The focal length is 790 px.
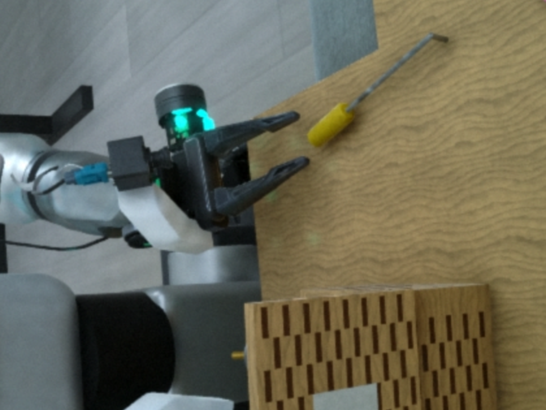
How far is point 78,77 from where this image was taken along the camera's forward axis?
7.743 ft

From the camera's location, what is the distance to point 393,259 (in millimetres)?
516

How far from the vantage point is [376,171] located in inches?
20.86

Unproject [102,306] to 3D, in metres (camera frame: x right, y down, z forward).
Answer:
(-0.164, 0.097, 0.748)

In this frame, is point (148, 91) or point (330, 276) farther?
point (148, 91)

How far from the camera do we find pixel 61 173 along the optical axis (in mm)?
656

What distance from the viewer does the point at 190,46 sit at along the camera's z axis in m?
1.686

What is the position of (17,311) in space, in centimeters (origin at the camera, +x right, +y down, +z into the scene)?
(-22.7, 9.5, 69.3)

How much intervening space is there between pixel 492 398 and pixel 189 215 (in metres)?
0.269

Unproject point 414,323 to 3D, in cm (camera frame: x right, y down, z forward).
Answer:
(7.2, 6.0, 40.4)

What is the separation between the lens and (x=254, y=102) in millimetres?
1455

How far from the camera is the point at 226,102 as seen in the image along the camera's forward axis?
5.076ft

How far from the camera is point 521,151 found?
1.394 feet

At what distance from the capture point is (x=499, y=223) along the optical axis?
0.438m

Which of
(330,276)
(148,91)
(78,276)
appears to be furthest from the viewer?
(78,276)

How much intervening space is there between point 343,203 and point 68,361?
0.321 meters

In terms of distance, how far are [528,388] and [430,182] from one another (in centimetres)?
13.3

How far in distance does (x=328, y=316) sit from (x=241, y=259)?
52.7 centimetres

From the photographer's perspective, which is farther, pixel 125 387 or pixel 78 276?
pixel 78 276

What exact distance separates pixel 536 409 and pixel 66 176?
0.341m

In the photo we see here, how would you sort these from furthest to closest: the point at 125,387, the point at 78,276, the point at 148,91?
the point at 78,276
the point at 148,91
the point at 125,387

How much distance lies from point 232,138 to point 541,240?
26.3 centimetres
